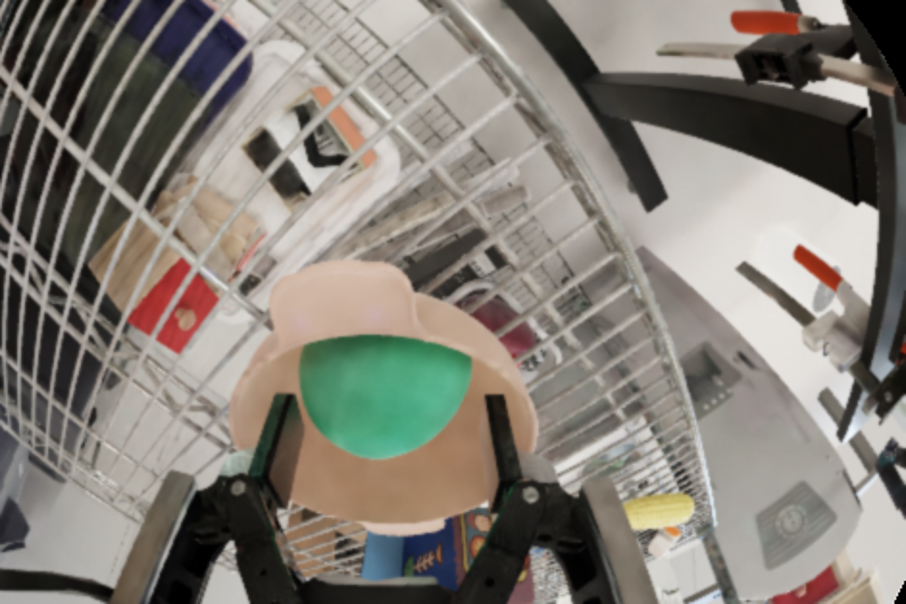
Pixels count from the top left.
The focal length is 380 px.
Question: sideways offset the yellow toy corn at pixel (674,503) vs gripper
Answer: 246 millimeters right.

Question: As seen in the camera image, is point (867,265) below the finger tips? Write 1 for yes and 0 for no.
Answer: 0.

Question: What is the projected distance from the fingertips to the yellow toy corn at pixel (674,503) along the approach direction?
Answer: 21 millimeters.

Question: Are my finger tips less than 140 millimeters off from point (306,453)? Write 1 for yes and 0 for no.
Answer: 1

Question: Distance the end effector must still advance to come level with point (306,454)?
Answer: 7 millimeters.

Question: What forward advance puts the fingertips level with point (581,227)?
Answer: 38 millimeters.

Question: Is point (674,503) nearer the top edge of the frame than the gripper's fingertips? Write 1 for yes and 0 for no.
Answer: 0.

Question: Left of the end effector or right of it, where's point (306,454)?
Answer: Left.

